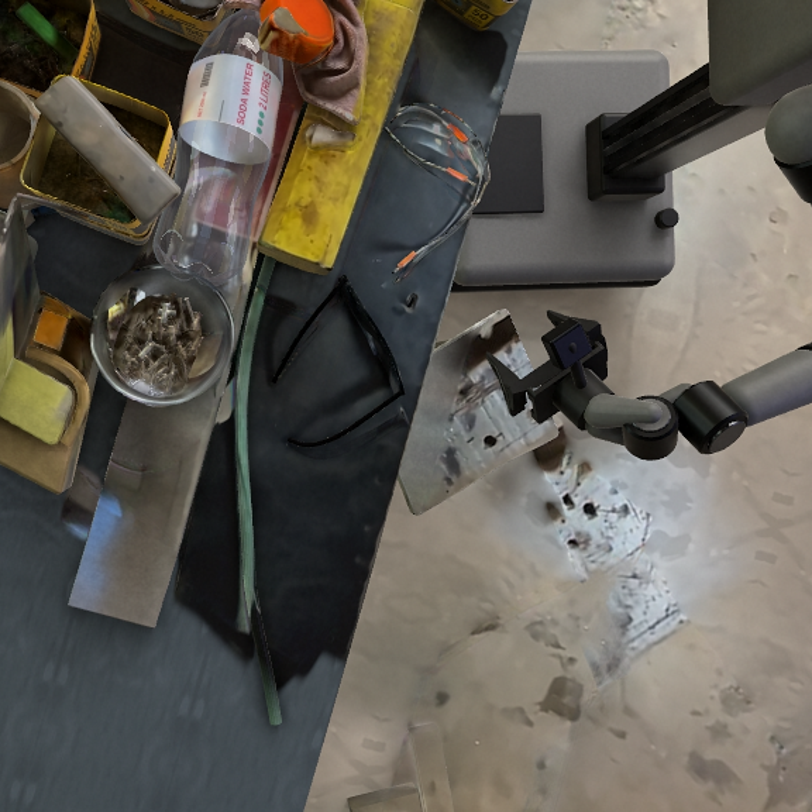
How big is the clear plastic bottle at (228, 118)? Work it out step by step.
Real size ≈ 32.1 cm
Edge pixels: (195, 277), (251, 10)
Size in the image = √((251 − 195)² + (277 − 10)²) = 273 px
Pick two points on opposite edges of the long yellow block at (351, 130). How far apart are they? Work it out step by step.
Real size ≈ 9.3 cm
Edge pixels: (304, 114), (378, 140)
Size in the image = √((378 − 304)² + (140 − 114)²) = 78 px
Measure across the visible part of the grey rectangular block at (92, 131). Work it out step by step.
Real size ≈ 17.0 cm
Edge pixels: (51, 86), (164, 209)
Size in the image = √((164 − 51)² + (209 − 86)²) = 167 px
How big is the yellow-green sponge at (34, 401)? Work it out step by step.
Real size ≈ 8.2 cm
Edge pixels: (3, 384), (67, 420)
Size in the image = √((67 − 3)² + (420 − 384)²) = 73 px
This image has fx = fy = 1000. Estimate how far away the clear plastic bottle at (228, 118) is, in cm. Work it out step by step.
Distance from the camera = focal length × real size ÷ size in the image = 1000 × 32.1 ÷ 273 = 117.6 cm
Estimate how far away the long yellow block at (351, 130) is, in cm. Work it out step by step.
Distance from the camera = focal length × real size ÷ size in the image = 1000 × 9.3 ÷ 78 = 119.2 cm
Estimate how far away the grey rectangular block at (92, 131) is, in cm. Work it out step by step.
Distance from the camera = focal length × real size ÷ size in the image = 1000 × 17.0 ÷ 167 = 101.8 cm
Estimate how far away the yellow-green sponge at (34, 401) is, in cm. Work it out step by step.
Distance from the camera = focal length × real size ÷ size in the image = 1000 × 8.2 ÷ 73 = 112.3 cm
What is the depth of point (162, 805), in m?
1.27
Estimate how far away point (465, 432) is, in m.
1.65
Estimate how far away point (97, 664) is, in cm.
126.0
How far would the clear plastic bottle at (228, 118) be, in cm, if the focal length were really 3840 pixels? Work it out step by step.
Distance from the camera = focal length × real size ÷ size in the image = 3840 × 32.1 ÷ 273 = 451.5 cm
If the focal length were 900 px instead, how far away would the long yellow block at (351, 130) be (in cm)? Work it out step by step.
Distance from the camera = focal length × real size ÷ size in the image = 900 × 9.3 ÷ 78 = 107.3 cm
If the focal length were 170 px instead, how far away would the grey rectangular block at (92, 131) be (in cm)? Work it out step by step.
Distance from the camera = focal length × real size ÷ size in the image = 170 × 17.0 ÷ 167 = 17.3 cm
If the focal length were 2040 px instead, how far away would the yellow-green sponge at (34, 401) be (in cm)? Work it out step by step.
Distance from the camera = focal length × real size ÷ size in the image = 2040 × 8.2 ÷ 73 = 229.2 cm
